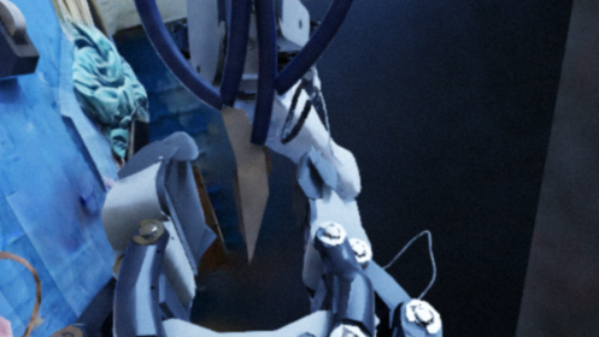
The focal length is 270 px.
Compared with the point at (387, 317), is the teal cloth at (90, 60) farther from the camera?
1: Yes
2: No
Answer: 1
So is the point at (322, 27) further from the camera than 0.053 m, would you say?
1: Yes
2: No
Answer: 1
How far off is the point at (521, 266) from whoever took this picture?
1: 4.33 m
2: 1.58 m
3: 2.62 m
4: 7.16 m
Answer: 2
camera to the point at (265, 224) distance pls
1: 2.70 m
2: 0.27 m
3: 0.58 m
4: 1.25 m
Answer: 4
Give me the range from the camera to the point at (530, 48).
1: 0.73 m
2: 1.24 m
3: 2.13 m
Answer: 2
